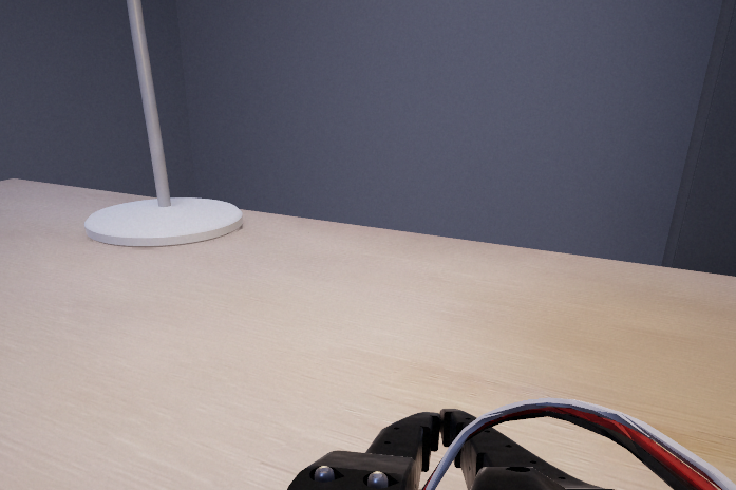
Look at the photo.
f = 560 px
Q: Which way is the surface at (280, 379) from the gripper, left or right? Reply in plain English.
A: Should be left.
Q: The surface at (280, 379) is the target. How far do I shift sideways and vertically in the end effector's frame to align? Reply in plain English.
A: Go 0.053 m left and 0.038 m down.
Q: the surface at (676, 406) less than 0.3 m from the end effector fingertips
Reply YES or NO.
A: YES.
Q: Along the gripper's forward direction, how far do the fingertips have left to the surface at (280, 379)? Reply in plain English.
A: The surface at (280, 379): 0.125 m.
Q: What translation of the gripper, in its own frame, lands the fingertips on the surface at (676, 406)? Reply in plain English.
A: Move the gripper 0.155 m right, 0.043 m down and 0.103 m forward.
